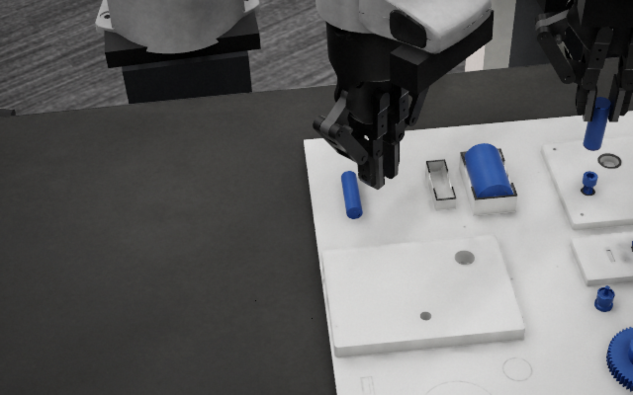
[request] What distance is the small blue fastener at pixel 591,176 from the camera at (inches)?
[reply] 35.0 inches
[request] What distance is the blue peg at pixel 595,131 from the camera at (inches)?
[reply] 34.0 inches
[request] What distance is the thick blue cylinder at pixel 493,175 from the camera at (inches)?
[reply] 34.7 inches
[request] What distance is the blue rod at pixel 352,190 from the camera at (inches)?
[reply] 35.5 inches
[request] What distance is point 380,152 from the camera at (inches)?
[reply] 32.4 inches
